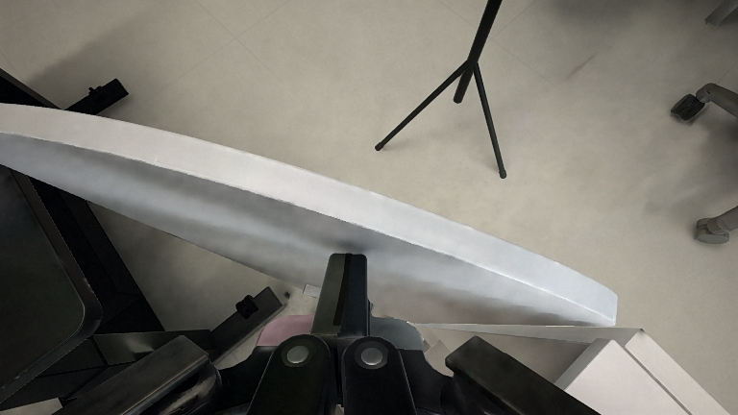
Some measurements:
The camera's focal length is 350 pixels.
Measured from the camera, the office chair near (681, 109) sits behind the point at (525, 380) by 982 mm.
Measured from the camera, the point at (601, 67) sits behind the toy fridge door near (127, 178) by 1038 mm.
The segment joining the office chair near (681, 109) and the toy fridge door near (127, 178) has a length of 1390 mm.
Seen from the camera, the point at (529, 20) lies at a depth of 1208 mm.
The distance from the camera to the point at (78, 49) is 1209 mm.
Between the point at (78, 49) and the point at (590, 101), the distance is 1700 mm.
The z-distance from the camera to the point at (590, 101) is 1103 mm.
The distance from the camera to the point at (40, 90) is 1158 mm.
